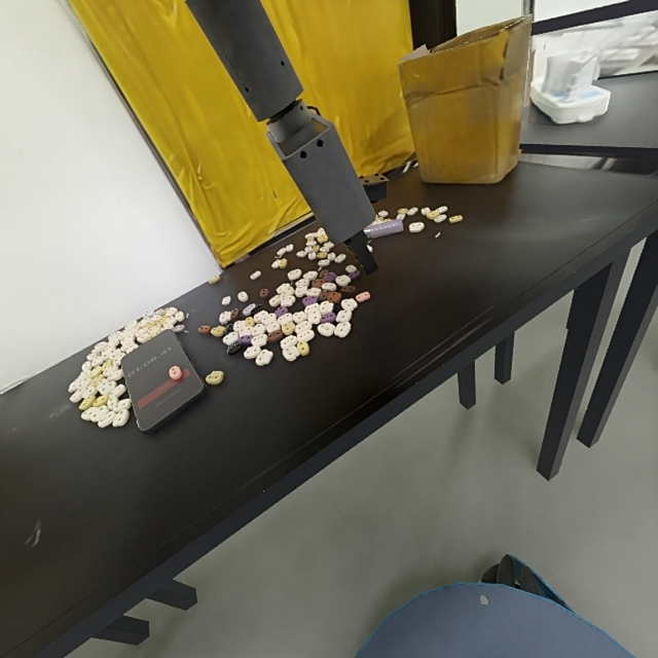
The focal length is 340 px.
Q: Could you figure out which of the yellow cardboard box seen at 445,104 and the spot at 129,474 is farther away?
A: The yellow cardboard box seen at 445,104.
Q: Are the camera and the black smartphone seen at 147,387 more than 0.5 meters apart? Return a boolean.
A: False
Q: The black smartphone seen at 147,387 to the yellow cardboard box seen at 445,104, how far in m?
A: 0.546 meters.
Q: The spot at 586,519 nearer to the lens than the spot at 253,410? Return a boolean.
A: False
